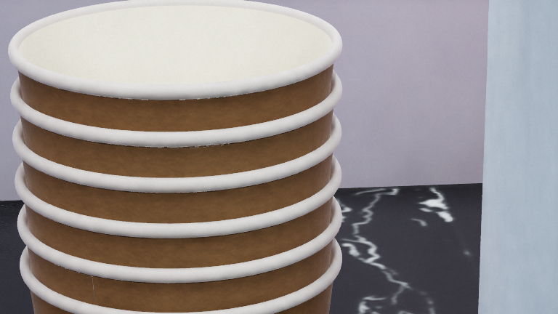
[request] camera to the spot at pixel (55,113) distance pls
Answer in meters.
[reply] 0.514
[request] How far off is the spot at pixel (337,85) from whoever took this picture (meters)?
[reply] 0.538
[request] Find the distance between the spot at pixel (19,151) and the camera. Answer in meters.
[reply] 0.529
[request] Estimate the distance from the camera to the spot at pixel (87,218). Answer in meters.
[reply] 0.514
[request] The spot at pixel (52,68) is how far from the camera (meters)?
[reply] 0.559
